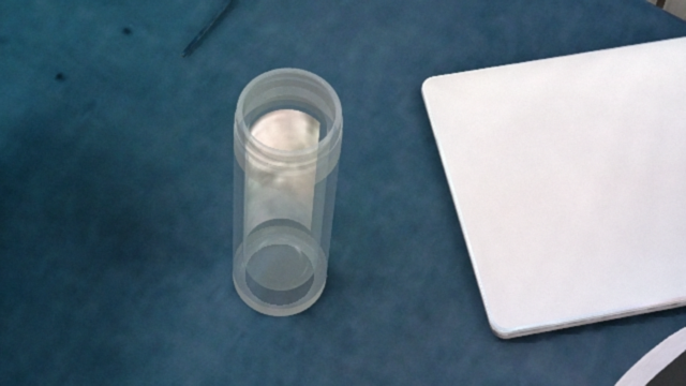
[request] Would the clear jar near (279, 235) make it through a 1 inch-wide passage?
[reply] no
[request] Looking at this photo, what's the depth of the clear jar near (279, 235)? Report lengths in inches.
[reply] about 39.8 inches
